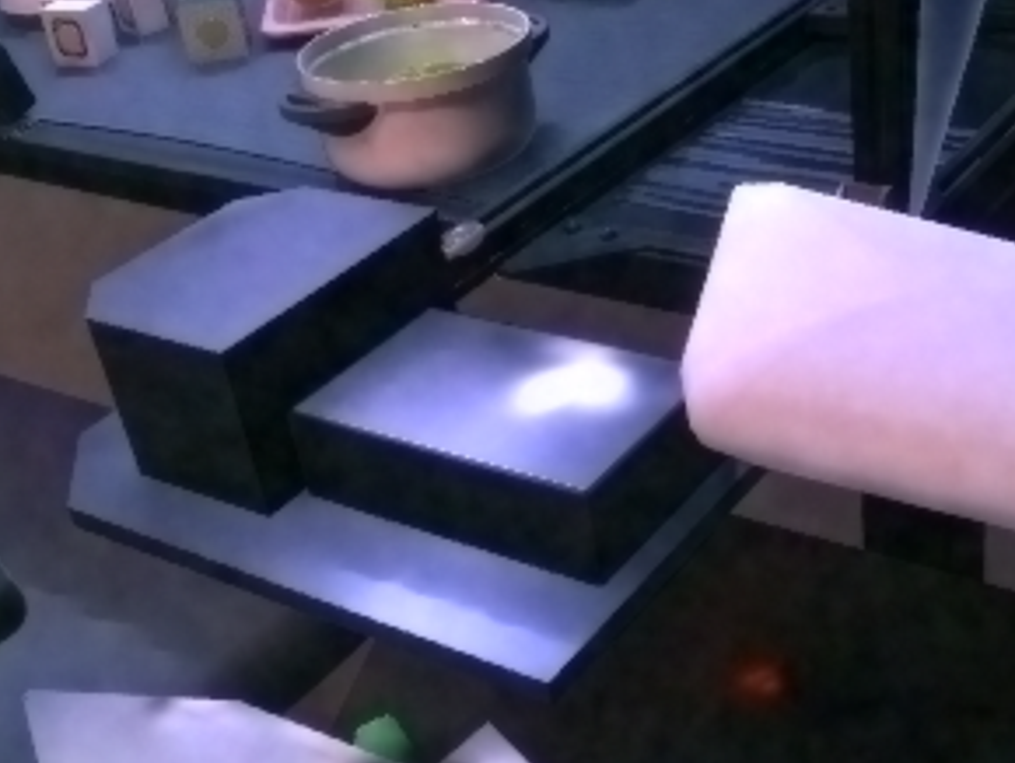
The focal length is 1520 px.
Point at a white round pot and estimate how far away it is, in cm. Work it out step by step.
Pixel: (358, 145)
Edges: (280, 96), (535, 96)
Size in pixels = 535 - 280 = 255 px
Physical size: about 12.4 cm
Depth = focal length * physical size / size in pixels = 1520 * 12.4 / 255 = 73.9 cm
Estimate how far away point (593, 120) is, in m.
0.79
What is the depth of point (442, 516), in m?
0.45
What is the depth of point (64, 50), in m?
0.99
